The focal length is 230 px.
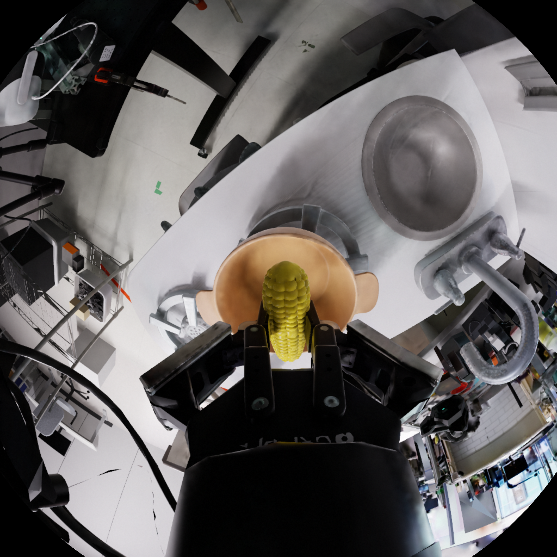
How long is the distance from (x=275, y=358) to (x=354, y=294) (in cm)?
19.8

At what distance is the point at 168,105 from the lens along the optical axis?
0.84 meters

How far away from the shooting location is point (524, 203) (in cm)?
17.2

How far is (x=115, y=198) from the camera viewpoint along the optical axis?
1.10 meters

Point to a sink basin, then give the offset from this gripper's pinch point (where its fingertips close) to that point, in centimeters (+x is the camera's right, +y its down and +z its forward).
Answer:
[421, 148], offset (17.6, -18.9, 5.0)

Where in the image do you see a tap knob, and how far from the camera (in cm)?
(443, 285), 21.8 cm

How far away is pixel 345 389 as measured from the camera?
88 millimetres

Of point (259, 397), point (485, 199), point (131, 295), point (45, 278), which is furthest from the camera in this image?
point (45, 278)

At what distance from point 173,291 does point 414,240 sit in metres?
0.30

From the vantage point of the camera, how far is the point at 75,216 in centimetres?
115.3

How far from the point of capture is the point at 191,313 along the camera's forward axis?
27.3 centimetres

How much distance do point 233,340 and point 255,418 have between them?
6.1 cm

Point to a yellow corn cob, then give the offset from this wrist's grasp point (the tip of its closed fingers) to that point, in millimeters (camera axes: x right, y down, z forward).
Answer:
(285, 276), offset (-2, -25, -40)

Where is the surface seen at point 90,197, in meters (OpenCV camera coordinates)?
(-1.200, -0.516, 1.090)

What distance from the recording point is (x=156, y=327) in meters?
0.32

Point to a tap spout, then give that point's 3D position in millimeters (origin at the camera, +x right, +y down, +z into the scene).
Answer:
(479,370), at (207, 95, 164)

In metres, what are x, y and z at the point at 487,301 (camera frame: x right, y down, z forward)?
(0.661, 0.073, 0.530)

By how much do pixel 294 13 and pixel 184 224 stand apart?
124.4 centimetres

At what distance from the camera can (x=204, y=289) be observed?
281mm

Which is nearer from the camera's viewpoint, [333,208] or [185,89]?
[333,208]

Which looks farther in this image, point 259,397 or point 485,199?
point 485,199
